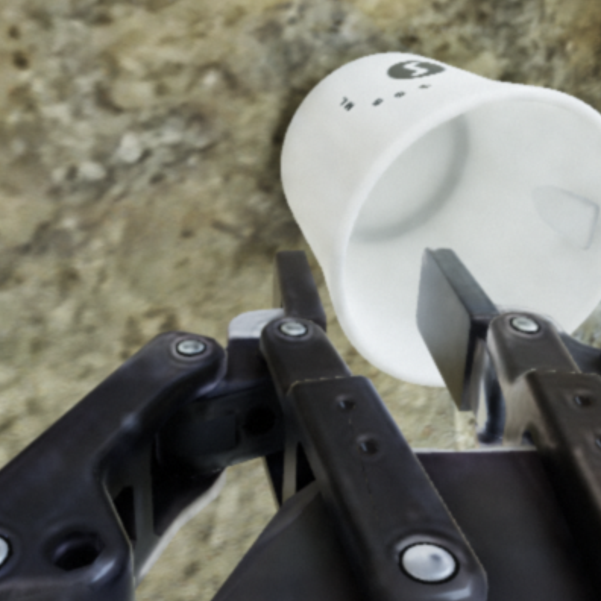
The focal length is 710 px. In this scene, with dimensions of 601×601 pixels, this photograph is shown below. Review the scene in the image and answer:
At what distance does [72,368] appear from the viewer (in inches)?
11.46

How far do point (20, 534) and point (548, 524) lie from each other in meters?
0.061

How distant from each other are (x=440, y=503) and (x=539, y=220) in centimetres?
18.2

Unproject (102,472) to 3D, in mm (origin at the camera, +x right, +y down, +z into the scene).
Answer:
(-25, 21, 90)

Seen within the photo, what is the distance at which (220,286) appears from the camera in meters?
0.291

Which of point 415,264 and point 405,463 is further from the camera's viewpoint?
point 415,264

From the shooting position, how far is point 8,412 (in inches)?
11.55

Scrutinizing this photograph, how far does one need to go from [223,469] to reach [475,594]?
0.204 feet

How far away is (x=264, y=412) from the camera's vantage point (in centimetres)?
12.3

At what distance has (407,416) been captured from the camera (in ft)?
1.178

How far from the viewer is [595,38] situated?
0.281 metres

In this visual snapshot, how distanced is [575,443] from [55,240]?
0.700 ft

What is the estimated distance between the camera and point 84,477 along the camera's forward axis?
0.088 m

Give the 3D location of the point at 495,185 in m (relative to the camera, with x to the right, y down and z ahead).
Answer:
(0.073, -0.044, 0.267)

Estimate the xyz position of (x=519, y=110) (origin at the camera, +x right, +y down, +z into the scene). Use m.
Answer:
(0.069, -0.060, 0.221)

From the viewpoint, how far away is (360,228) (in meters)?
0.289

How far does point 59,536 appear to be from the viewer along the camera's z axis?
0.080m

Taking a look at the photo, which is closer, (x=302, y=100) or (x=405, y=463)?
(x=405, y=463)

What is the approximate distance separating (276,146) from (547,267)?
0.106 metres

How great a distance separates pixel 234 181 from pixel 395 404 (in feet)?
0.475
